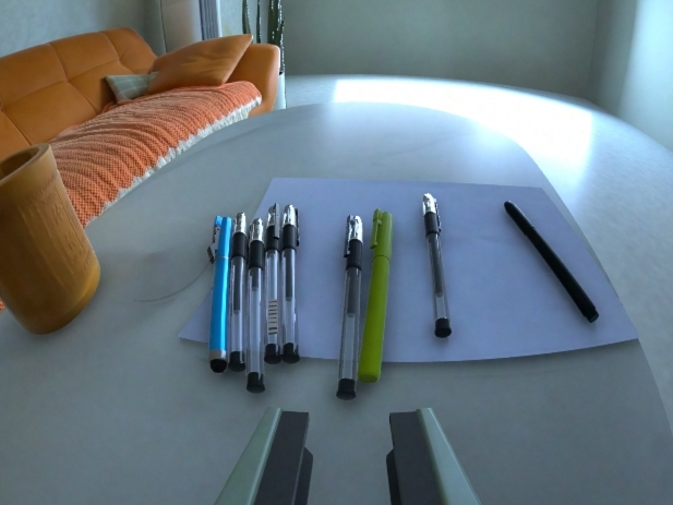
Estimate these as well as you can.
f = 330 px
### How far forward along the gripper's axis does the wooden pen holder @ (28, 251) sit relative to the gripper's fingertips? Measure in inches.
approximately 2.3 inches

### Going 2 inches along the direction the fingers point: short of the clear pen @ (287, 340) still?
yes

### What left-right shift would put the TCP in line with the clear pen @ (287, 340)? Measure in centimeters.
3.4 centimeters left

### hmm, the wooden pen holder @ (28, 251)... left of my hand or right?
left

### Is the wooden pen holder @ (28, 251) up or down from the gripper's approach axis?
up

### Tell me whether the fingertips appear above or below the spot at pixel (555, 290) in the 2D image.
below

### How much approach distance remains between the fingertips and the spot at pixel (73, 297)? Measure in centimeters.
approximately 9.0 centimeters

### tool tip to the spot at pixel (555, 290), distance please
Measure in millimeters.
approximately 184 millimeters

